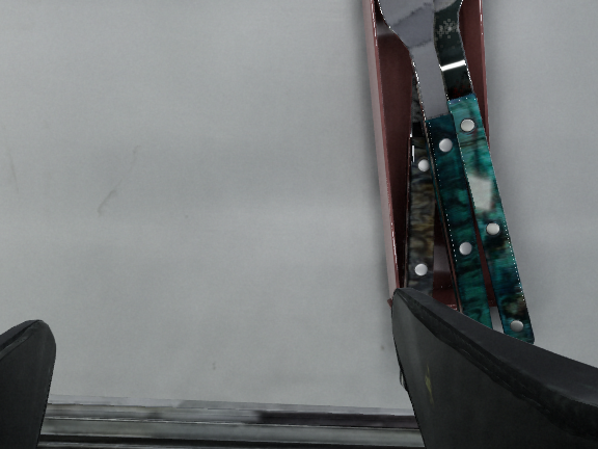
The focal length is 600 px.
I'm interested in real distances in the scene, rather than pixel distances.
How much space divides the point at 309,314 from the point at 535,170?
0.424 ft

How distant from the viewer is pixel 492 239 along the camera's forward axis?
266 mm

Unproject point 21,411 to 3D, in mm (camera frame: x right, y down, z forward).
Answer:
(-58, 39, 122)

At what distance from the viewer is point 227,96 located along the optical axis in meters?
0.277

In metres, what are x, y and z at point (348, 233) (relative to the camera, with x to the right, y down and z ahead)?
(0.024, 0.004, 0.294)

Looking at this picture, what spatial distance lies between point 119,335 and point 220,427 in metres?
0.078

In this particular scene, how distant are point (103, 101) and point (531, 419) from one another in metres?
0.241

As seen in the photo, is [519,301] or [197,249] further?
[197,249]

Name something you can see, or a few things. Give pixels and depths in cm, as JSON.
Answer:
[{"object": "teal handled utensil", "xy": [446, 172], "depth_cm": 25.8}, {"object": "teal handled spoon", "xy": [464, 91], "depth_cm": 25.6}]

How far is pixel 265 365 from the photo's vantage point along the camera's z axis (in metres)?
0.307

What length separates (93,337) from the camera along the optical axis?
0.979 ft

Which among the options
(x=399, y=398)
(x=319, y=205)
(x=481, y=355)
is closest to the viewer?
(x=481, y=355)

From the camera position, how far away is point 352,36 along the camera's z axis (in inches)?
10.82

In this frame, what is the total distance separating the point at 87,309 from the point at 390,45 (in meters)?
0.194

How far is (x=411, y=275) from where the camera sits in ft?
0.884

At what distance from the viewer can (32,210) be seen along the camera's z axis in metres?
0.283

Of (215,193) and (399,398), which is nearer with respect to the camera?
(215,193)

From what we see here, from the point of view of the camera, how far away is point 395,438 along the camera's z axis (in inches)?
13.11
